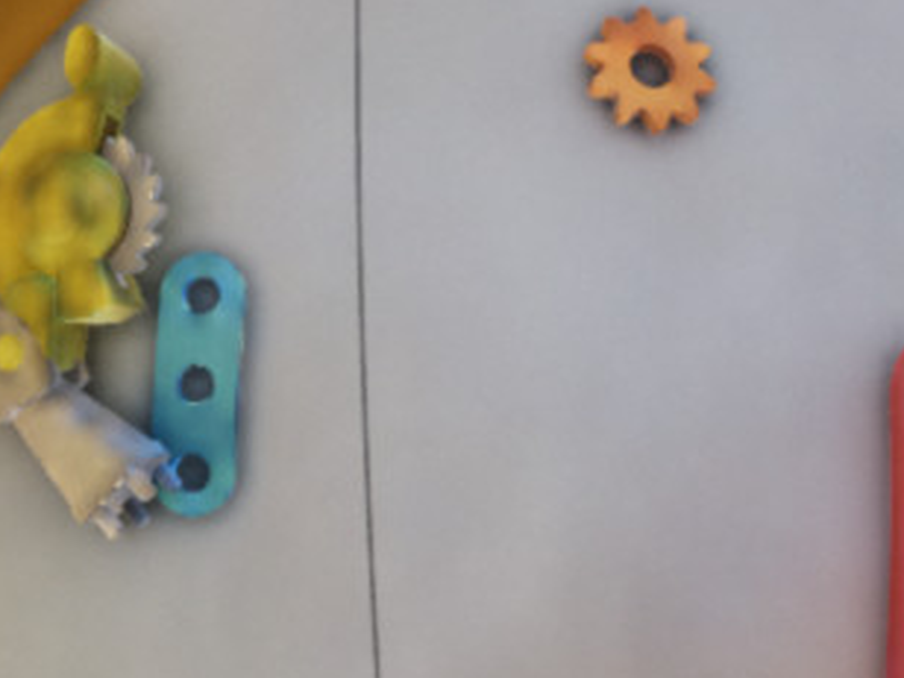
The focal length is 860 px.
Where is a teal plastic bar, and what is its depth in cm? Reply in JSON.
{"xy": [212, 344], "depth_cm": 32.2}
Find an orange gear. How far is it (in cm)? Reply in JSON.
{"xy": [673, 98], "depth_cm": 32.2}
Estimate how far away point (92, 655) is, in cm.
33.6
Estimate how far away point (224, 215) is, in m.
0.33
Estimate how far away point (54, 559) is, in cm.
33.2
